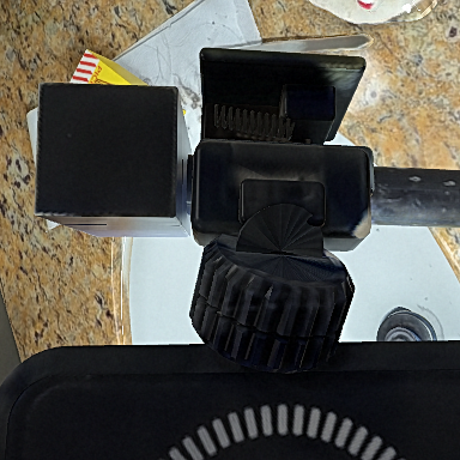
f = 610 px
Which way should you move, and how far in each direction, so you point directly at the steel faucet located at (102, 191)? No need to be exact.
3 centimeters left, 4 centimeters up.
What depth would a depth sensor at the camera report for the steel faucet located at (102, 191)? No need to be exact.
Roughly 11 centimeters.
